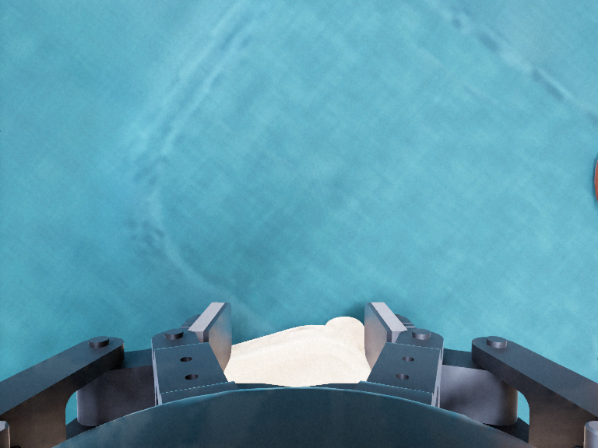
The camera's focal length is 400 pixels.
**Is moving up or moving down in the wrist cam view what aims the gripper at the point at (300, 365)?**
down

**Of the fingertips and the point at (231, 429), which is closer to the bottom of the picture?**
the point at (231, 429)

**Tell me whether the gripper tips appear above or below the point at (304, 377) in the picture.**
above

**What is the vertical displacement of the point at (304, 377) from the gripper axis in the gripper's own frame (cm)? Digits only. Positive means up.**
-2.1

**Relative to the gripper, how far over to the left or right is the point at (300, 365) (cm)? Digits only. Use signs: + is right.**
0.1

